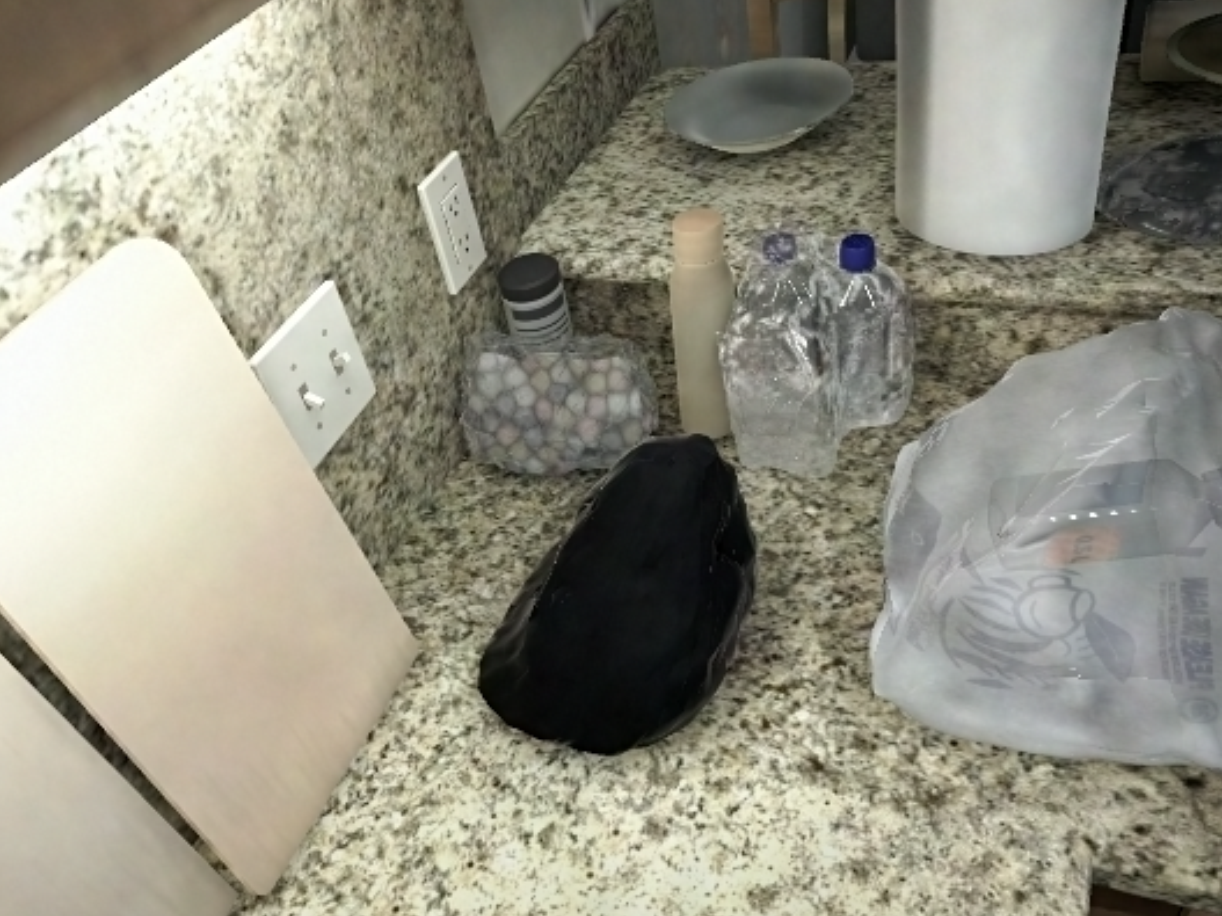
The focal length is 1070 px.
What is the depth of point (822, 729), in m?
0.783
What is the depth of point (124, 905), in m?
0.692
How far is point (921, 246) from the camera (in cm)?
101.1
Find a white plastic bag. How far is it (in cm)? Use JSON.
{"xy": [1042, 569], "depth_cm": 62.0}
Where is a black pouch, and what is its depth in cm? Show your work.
Location: (629, 634)
Opposite edges: (546, 742), (735, 473)
Size in pixels = √((735 − 546)² + (742 − 473)²) = 329 px
True size ≈ 24.7 cm
Distance from the camera = focal length × true size / size in pixels = 1070 × 24.7 / 329 = 80.3 cm
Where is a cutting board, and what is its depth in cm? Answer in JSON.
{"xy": [149, 430], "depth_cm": 68.7}
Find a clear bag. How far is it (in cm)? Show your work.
Location: (536, 409)
Opposite edges: (464, 403), (658, 403)
Size in pixels = 658 − 464 = 194 px
True size ≈ 18.8 cm
Distance from the camera = focal length × true size / size in pixels = 1070 × 18.8 / 194 = 103.7 cm
